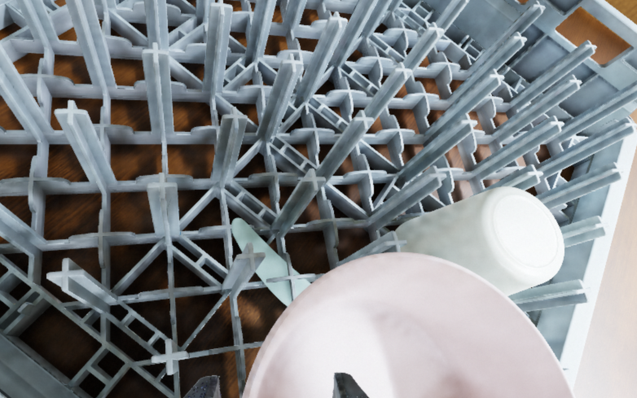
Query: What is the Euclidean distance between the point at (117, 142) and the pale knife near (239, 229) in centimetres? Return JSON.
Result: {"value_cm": 10.8}
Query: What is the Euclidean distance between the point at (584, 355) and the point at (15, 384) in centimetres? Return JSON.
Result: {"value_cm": 40.0}
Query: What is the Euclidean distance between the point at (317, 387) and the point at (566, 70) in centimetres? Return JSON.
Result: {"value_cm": 34.5}
